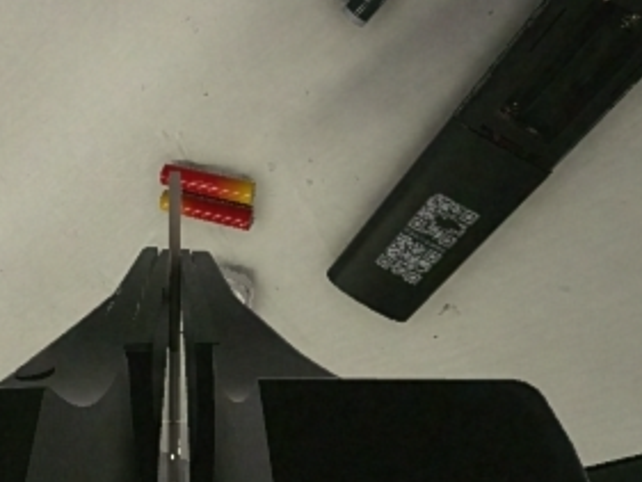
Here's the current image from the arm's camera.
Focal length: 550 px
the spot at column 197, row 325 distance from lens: 99 millimeters
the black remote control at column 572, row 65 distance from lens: 199 millimeters
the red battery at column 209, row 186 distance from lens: 236 millimeters
